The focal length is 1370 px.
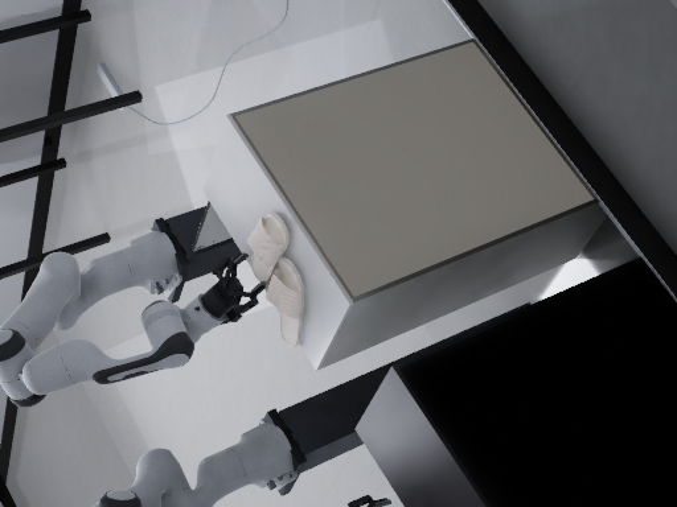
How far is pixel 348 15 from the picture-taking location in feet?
14.413

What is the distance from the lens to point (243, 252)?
3.453 m

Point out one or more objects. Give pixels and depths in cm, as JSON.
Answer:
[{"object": "white slipper", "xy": [265, 239], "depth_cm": 330.0}]

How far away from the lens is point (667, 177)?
342.2 centimetres

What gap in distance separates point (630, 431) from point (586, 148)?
83.1cm

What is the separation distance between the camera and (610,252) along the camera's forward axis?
3693mm

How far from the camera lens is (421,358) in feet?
10.190

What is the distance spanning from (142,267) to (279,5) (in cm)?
133.6

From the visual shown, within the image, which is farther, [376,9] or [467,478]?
[376,9]

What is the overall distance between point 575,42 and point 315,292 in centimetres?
96.9

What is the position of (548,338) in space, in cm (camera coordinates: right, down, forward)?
(49.6, 20.2, 323.4)

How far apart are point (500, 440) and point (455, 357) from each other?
0.222 metres

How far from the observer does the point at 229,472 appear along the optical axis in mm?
3520

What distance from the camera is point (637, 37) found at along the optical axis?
10.999ft

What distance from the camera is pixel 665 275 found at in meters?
3.435

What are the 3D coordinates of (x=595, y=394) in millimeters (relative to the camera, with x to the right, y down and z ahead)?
(599, 328, 3179)

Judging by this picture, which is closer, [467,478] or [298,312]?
[467,478]

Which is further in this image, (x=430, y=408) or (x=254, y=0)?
(x=254, y=0)
